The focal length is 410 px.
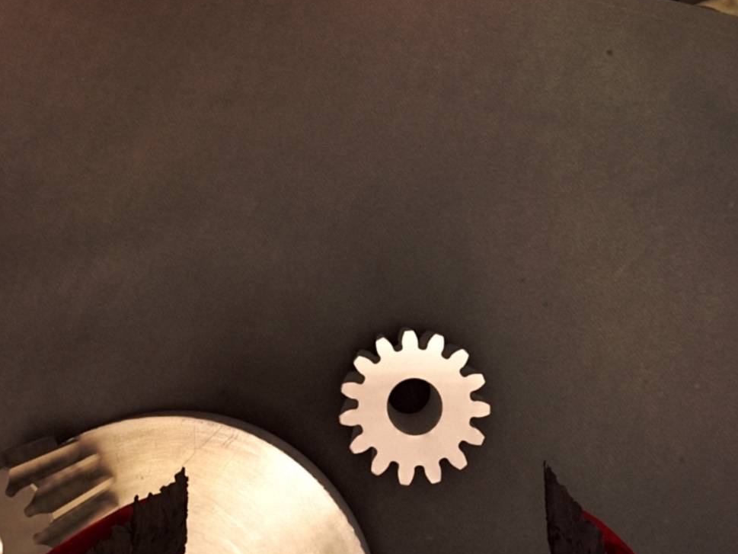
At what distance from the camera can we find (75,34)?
155 mm

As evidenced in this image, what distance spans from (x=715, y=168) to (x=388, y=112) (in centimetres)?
11.9

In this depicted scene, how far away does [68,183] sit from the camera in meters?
0.15

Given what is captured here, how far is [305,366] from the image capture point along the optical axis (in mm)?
141

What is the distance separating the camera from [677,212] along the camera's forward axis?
0.470 ft

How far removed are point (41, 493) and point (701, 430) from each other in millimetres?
198

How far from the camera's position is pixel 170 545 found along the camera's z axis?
72mm

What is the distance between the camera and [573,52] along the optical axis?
0.15 meters

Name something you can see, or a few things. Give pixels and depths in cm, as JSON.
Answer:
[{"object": "metal gear", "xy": [372, 414], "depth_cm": 11.5}]

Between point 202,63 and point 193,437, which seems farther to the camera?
point 202,63

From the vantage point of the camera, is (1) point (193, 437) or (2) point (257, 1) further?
(2) point (257, 1)

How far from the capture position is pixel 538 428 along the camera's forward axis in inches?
5.41

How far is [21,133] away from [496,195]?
174 millimetres

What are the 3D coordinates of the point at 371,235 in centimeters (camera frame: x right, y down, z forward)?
(0.1, -1.5, 14.5)

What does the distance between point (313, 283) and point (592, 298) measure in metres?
0.10

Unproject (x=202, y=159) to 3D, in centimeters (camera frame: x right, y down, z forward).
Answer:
(-6.0, -4.2, 14.9)

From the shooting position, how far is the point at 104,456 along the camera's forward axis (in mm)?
132
